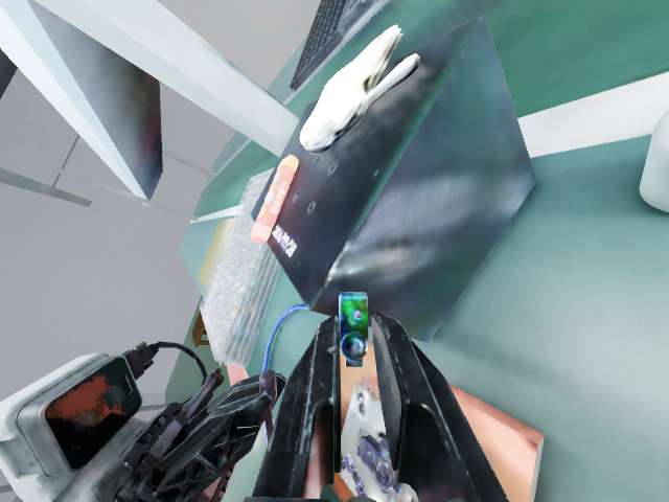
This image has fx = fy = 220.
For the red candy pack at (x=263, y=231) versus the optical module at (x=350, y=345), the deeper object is the red candy pack.
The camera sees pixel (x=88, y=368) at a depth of 12.4 centimetres.
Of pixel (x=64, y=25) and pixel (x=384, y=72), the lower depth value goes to pixel (x=384, y=72).
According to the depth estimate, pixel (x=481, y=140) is 11.1 centimetres from the camera.
